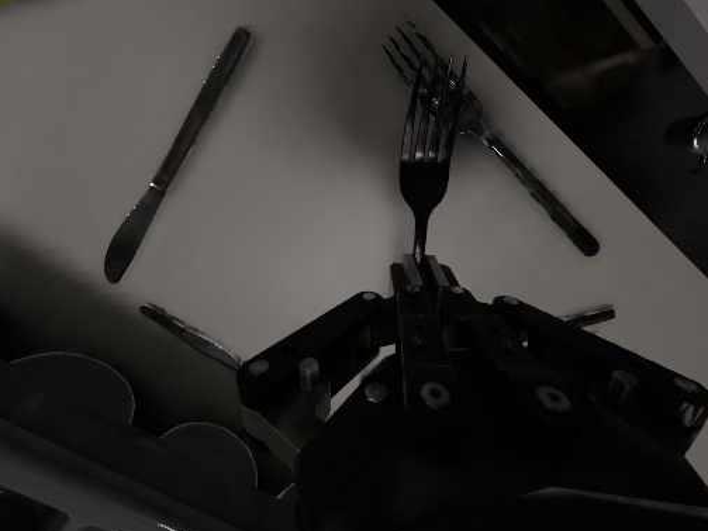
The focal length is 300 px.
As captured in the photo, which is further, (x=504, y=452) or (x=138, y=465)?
(x=138, y=465)

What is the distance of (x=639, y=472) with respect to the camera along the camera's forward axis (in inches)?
2.43

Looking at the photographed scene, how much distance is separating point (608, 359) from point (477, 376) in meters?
0.040

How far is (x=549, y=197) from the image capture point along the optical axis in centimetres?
19.7

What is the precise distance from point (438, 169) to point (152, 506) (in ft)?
0.873

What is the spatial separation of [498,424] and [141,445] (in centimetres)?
28.8

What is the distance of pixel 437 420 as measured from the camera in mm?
62

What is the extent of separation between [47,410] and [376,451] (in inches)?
11.22

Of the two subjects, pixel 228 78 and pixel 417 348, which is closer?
pixel 417 348

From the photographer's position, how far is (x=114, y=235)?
23.1 centimetres

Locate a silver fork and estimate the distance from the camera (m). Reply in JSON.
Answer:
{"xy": [418, 185], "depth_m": 0.148}

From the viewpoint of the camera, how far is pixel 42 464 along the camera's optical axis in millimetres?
187

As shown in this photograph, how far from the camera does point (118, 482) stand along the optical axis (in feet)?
0.659

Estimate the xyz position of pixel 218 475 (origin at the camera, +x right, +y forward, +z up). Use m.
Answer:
(-0.113, 0.273, -0.177)

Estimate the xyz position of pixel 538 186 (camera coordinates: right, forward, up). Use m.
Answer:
(0.122, 0.193, 0.052)

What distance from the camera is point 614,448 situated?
66 millimetres

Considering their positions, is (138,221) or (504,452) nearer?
(504,452)

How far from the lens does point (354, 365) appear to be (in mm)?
111
